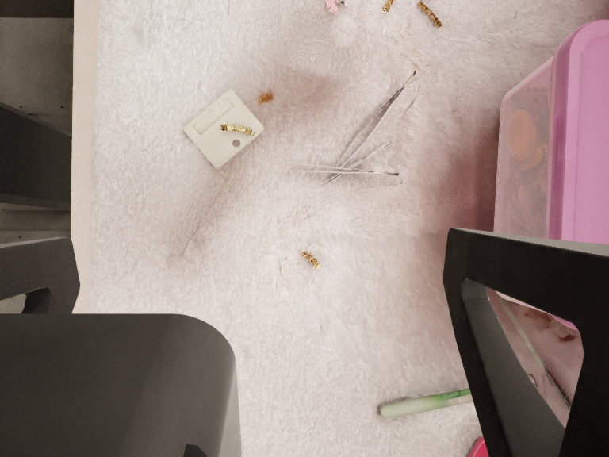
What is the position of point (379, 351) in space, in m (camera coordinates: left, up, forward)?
(-0.057, -0.093, 0.425)

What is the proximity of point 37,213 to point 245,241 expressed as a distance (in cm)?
61.2

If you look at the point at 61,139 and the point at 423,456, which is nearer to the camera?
the point at 423,456

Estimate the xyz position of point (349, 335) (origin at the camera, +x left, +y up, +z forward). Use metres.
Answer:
(-0.034, -0.081, 0.426)

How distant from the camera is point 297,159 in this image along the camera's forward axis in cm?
42.6

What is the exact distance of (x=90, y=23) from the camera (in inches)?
16.89

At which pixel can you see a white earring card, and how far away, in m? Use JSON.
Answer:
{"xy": [206, 126], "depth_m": 0.423}

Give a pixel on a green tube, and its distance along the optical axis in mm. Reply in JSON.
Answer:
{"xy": [446, 401], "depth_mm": 414}

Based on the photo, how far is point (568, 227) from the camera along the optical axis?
0.31 metres

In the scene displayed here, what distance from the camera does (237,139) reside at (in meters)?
0.42

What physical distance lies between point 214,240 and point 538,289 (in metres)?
0.35

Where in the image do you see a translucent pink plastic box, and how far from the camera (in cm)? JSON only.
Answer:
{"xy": [523, 131], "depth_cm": 37.4}

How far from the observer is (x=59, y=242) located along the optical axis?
0.13 metres

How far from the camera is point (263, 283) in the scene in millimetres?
423

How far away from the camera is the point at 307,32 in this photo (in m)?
0.43

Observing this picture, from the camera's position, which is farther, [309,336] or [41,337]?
[309,336]

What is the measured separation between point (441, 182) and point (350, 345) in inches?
5.60

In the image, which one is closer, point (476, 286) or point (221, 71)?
point (476, 286)

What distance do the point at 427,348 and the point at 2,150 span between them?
21.43 inches

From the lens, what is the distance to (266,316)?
16.68 inches
